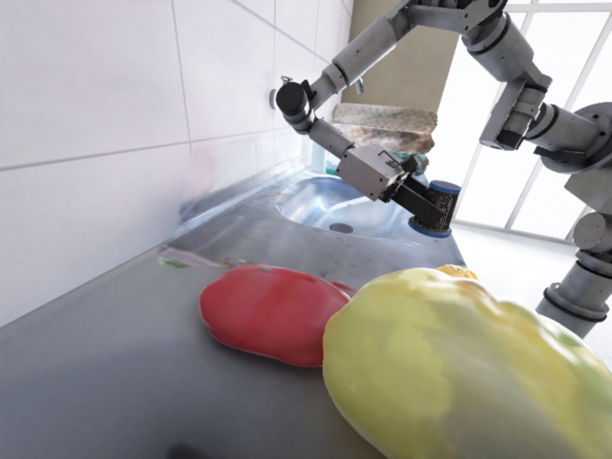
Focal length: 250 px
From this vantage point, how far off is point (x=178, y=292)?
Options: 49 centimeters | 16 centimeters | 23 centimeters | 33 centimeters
33 centimeters

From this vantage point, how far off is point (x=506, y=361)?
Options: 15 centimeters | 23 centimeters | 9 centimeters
15 centimeters

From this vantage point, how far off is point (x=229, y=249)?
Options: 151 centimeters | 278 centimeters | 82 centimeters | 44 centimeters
44 centimeters

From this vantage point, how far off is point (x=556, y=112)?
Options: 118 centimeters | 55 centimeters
55 centimeters

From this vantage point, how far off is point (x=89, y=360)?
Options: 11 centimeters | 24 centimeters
24 centimeters

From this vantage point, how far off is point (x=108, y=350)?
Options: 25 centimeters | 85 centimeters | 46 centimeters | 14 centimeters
25 centimeters

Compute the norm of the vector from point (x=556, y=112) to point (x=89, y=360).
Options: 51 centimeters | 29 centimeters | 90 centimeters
90 centimeters

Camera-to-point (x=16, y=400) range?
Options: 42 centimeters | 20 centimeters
20 centimeters

